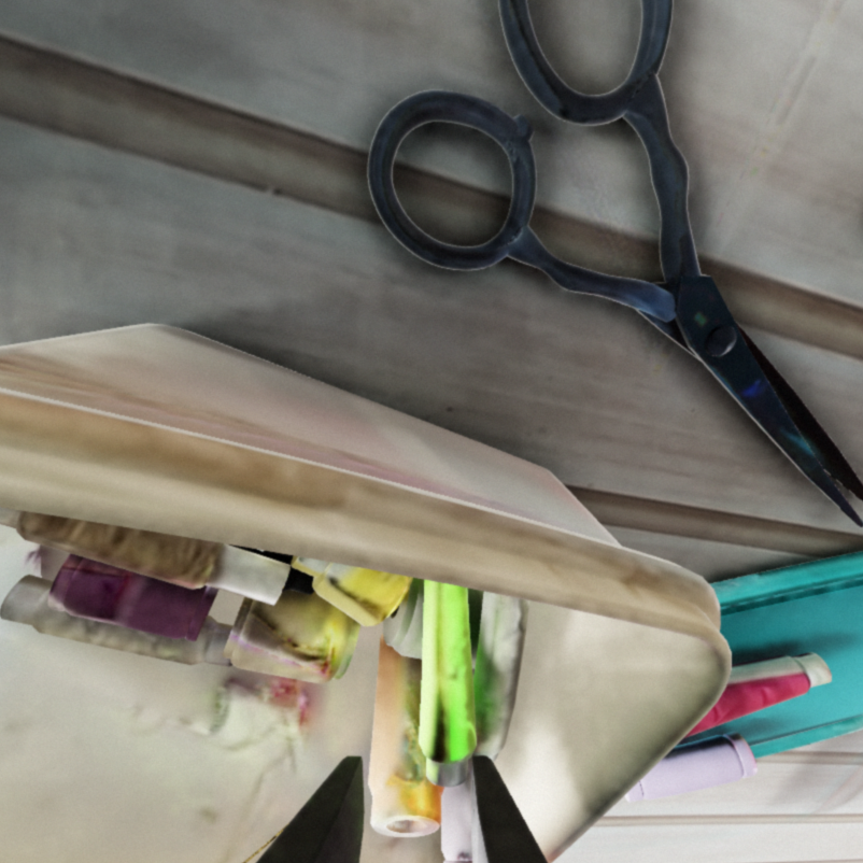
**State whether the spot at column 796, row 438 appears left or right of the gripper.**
Right

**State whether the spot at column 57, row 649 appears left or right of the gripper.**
Left

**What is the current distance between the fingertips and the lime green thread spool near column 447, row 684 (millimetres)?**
17 mm

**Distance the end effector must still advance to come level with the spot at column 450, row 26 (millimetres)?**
9 mm

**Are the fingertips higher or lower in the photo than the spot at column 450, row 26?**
Lower

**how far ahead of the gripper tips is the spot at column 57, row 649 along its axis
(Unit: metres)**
0.026 m

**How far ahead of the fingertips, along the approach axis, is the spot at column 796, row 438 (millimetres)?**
35 mm

